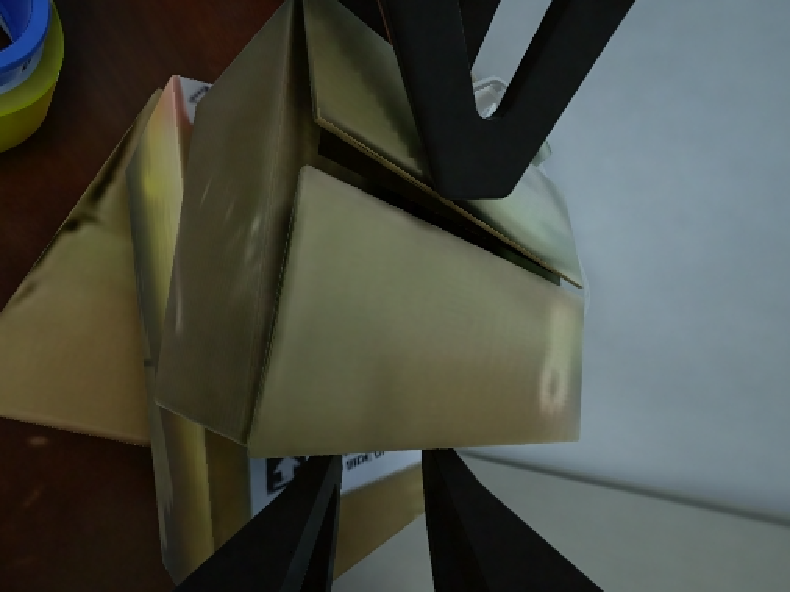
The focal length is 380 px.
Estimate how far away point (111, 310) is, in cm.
16.0
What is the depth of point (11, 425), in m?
0.171
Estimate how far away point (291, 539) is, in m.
0.064
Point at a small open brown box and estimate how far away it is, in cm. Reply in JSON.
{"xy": [316, 275], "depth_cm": 6.2}
